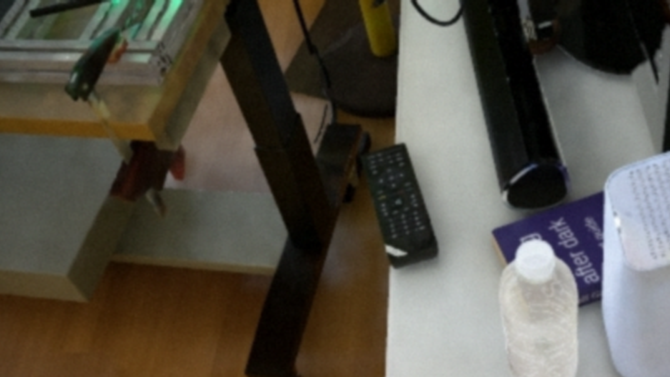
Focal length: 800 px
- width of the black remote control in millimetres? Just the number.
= 55
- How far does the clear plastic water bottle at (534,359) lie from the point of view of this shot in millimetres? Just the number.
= 687
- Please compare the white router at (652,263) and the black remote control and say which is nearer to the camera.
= white router
